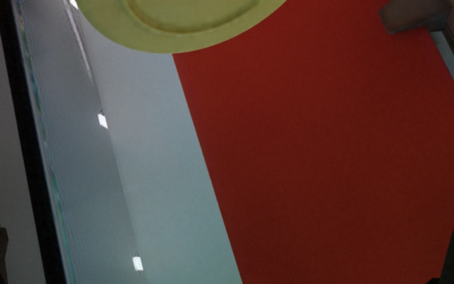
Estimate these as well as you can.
How much does the wrist need to advance for the fingertips to be even with point [101, 18]? Measure in centimeters. Format: JSON
Answer: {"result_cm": 1.9}
Work out how far point [223, 12] is from the camera's viewpoint. Measure in centimeters. Format: JSON
Answer: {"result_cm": 10.9}
Say how far the tool tip is from point [155, 15]. Measure in centimeters. Format: JSON
Answer: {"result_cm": 3.6}
By how much, and which way, is point [101, 18] off to the side of the gripper? Measure in centimeters. Format: JSON Positive means left.
Answer: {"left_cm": 2.4}
